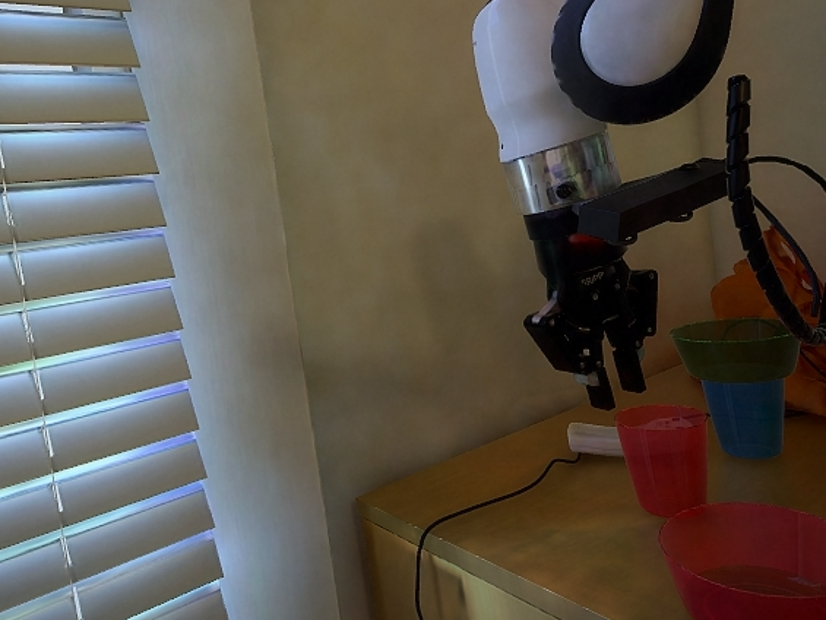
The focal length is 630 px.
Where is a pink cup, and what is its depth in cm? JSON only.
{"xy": [679, 474], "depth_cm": 53.7}
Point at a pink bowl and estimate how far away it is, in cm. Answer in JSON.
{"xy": [781, 609], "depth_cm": 35.8}
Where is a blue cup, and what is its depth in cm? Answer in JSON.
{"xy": [744, 418], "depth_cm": 63.6}
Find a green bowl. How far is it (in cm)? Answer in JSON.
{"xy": [772, 358], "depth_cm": 60.6}
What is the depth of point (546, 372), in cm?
90.9
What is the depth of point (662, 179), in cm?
47.2
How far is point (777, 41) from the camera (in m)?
1.044
